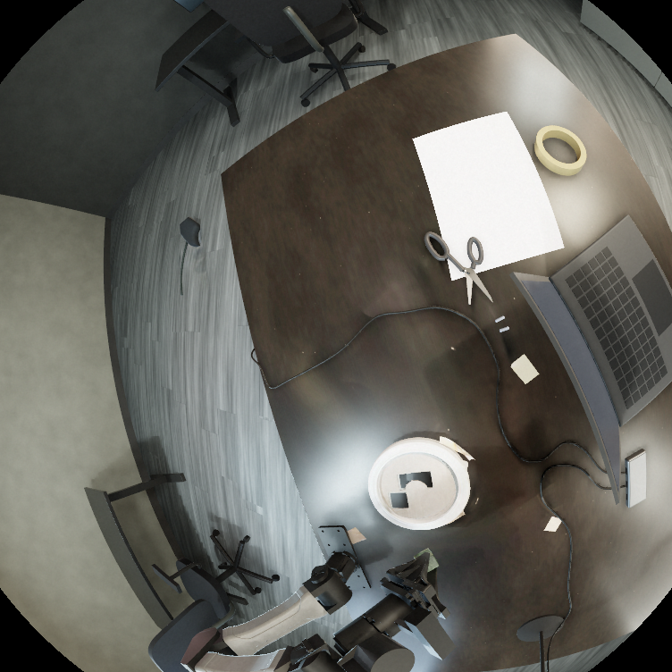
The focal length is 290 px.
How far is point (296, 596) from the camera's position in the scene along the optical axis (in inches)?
15.12

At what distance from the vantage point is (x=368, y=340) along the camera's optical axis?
1.648ft

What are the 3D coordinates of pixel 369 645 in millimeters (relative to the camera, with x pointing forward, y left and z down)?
(192, -38, 353)

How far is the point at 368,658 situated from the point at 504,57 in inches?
41.47

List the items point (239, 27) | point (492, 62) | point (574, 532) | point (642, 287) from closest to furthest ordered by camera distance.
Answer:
1. point (642, 287)
2. point (574, 532)
3. point (492, 62)
4. point (239, 27)

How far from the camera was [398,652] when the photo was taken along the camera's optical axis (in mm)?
172

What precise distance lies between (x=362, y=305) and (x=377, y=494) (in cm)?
34.5

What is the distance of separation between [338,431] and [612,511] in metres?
0.581

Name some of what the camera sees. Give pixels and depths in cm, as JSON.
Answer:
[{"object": "scissors", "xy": [470, 275], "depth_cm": 42.5}, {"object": "grey rectangular box", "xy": [634, 465], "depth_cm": 26.8}, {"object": "white disc", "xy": [450, 481], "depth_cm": 41.7}, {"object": "laptop", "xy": [621, 330], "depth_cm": 29.7}]

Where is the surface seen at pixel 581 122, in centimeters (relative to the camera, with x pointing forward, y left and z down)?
(30.5, -47.8, -41.6)

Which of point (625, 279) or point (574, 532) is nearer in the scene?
point (625, 279)

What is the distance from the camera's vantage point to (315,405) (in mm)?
548

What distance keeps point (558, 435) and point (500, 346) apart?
187mm

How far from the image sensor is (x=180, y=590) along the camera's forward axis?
1002 mm

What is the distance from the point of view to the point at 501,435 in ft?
1.313

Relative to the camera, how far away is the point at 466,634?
37.6 centimetres

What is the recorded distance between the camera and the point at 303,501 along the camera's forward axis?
0.561 m

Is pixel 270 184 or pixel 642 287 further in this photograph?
pixel 270 184
